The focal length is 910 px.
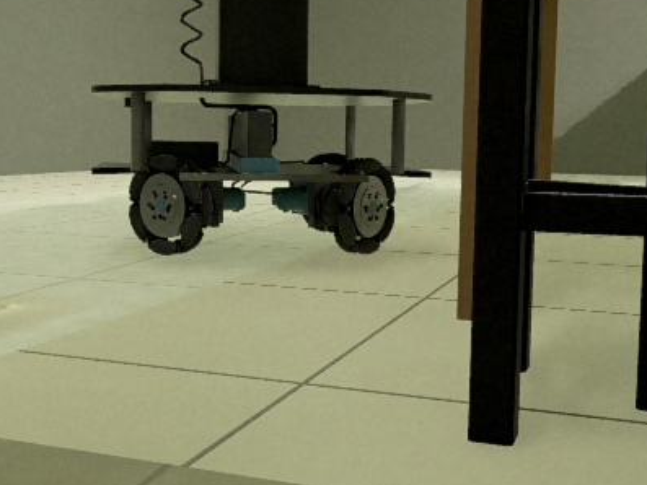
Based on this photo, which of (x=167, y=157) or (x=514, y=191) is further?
(x=167, y=157)

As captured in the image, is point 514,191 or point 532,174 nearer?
point 514,191

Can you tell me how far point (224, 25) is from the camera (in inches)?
55.52

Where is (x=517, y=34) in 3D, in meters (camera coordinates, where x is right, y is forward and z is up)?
(0.122, 0.567, 0.130)

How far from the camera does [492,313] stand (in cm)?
59.2

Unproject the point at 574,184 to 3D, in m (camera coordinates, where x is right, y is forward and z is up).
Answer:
(0.200, 0.726, 0.046)

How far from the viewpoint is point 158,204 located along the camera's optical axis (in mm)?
1339

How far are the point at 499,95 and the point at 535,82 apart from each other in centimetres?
19.6

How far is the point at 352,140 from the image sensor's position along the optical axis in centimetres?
171.6

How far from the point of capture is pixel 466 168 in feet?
3.195

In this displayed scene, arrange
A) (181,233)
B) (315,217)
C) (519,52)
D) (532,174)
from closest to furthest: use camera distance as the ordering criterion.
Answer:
(519,52), (532,174), (181,233), (315,217)

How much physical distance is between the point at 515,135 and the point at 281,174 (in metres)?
0.710

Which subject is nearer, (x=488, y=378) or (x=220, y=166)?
(x=488, y=378)

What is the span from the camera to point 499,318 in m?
0.591

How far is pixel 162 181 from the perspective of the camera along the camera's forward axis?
4.387 ft

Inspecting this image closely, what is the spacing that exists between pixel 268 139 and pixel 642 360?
70.0cm

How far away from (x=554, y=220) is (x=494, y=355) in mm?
96

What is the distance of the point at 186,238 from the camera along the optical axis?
51.70 inches

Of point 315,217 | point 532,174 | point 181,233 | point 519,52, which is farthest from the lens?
point 315,217

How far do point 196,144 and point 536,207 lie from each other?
0.946 meters

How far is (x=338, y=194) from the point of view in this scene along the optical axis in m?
1.345

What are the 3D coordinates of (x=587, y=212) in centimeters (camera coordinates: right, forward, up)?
(16.6, 57.3, 1.9)

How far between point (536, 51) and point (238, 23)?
75.0 cm
